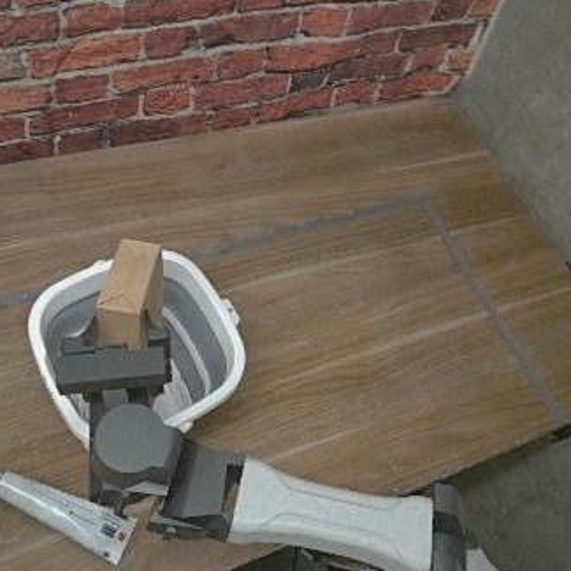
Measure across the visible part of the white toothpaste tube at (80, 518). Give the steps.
Actual size ~ 18.3 cm
Edge pixels: (0, 478), (128, 542)
Size in pixels = sqrt((128 - 0)**2 + (542 - 478)**2) = 143 px
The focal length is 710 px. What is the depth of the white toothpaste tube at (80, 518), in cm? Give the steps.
Distance = focal length * actual size / size in pixels = 710 * 18.3 / 143 = 90.9 cm
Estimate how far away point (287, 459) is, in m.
1.030
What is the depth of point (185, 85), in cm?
126.7
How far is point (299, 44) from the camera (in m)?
1.301
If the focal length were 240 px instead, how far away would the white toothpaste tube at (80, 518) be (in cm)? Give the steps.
Distance = focal length * actual size / size in pixels = 240 * 18.3 / 143 = 30.7 cm
